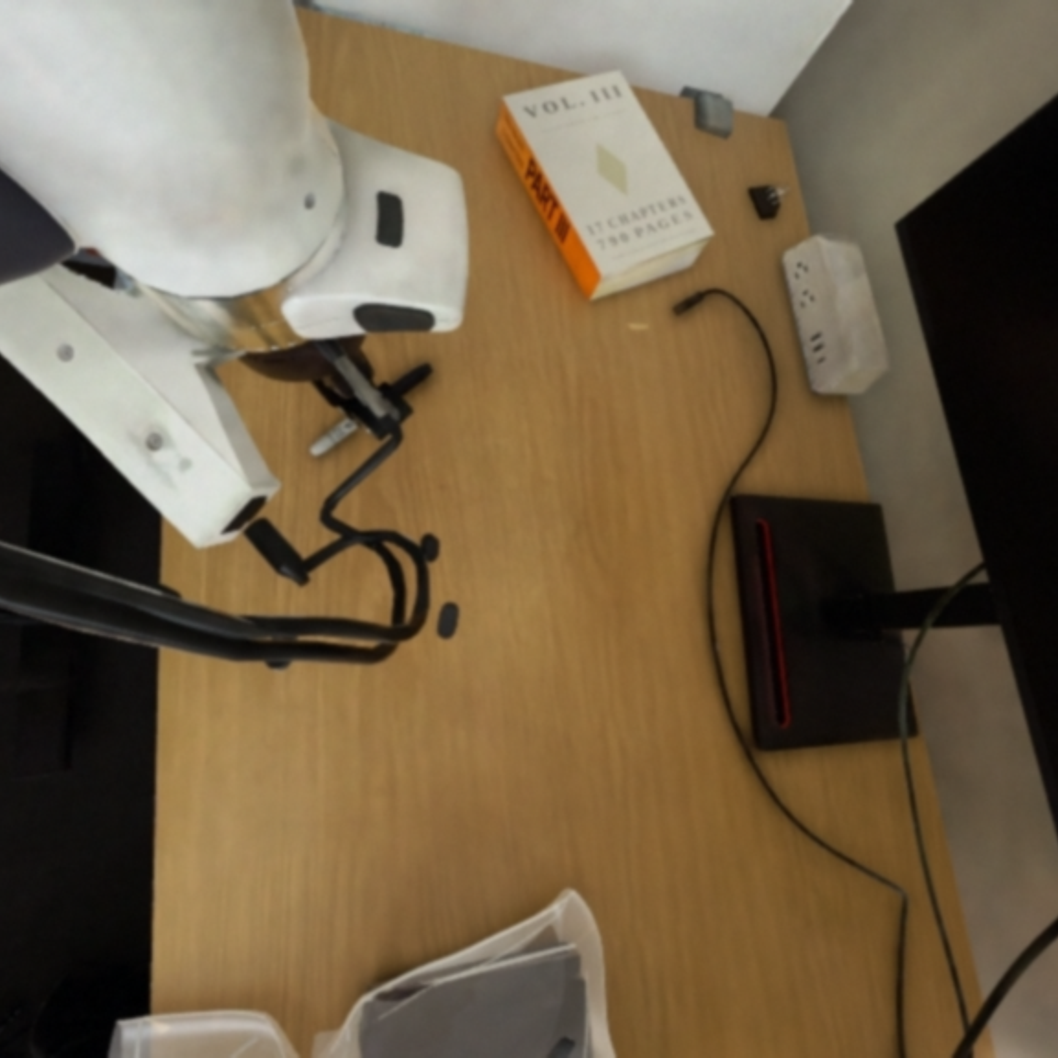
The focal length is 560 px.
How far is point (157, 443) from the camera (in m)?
0.225
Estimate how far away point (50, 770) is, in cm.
96.2
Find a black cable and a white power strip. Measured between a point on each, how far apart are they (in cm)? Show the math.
Black cable: pixel (691, 303), depth ≈ 63.8 cm
White power strip: pixel (844, 346), depth ≈ 64.0 cm
Gap in the image plane ≈ 18.2 cm
Depth gap = 64.0 - 63.8 = 0.2 cm
Straight-line distance = sqrt(gap in the image plane^2 + depth gap^2) = sqrt(18.2^2 + 0.2^2) = 18.2 cm
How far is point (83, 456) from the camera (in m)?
1.090
